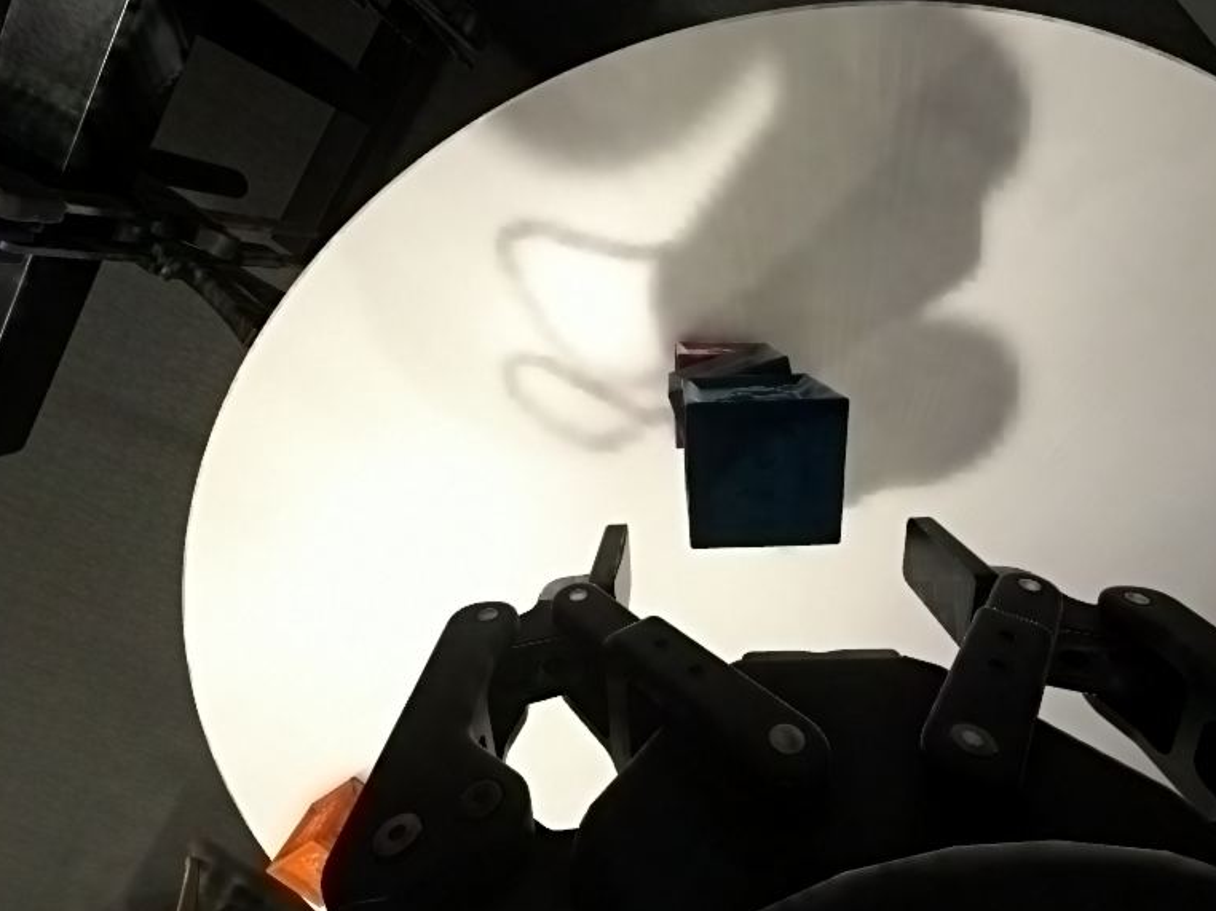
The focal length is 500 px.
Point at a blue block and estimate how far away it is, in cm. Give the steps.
Position in the image: (760, 471)
Opposite edges: (684, 463), (845, 458)
Apparent size = sqrt((845 - 684)^2 + (463 - 458)^2) = 161 px
Physical size ≈ 5.5 cm
Depth = focal length * physical size / apparent size = 500 * 5.5 / 161 = 17.1 cm
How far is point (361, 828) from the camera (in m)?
0.063
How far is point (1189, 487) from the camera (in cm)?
35.2
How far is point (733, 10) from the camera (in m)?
0.875
